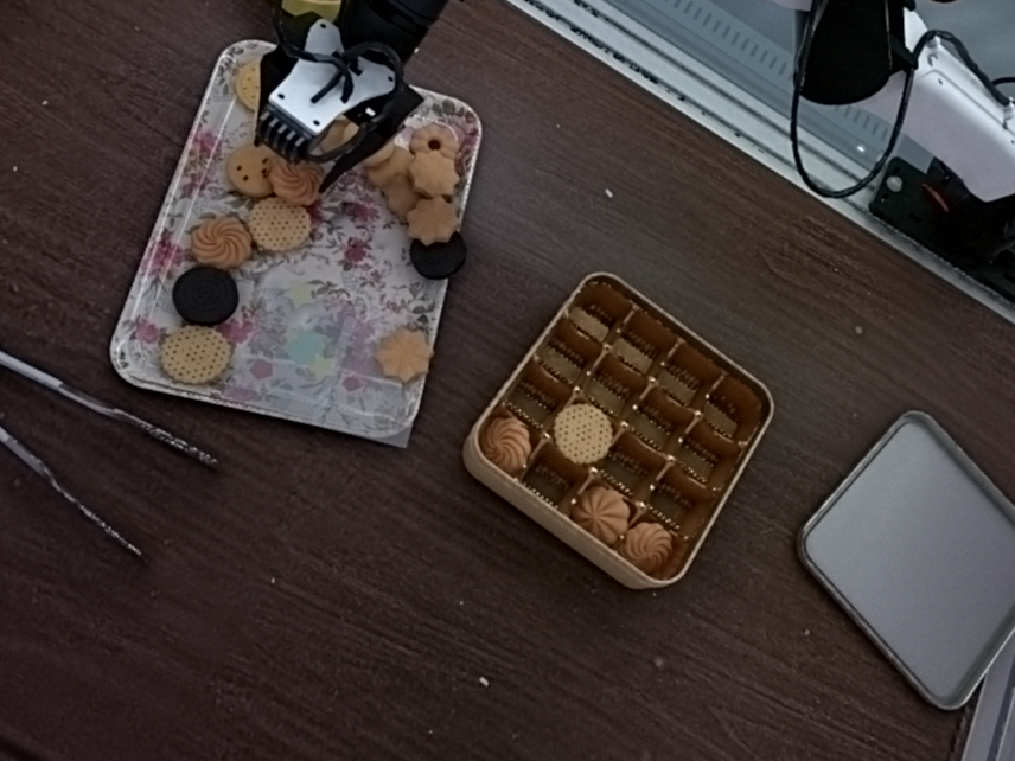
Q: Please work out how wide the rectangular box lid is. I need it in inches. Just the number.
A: 7.5
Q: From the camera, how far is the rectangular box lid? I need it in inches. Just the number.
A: 28.9
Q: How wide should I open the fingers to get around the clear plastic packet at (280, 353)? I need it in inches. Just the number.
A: 2.6
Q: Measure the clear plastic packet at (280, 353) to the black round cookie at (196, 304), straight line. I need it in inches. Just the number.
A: 2.7
